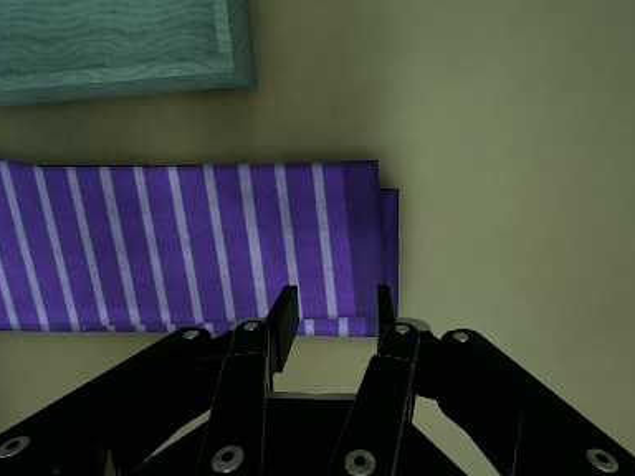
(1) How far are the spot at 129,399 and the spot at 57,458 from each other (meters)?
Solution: 0.023 m.
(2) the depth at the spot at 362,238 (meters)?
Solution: 0.247 m.
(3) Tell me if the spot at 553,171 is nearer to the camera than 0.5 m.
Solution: Yep.
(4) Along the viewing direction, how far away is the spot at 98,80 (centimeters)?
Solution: 22.6 cm.
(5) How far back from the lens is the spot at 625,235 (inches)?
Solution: 8.7 in.
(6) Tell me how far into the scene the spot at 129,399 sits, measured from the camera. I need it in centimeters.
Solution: 10.0 cm.
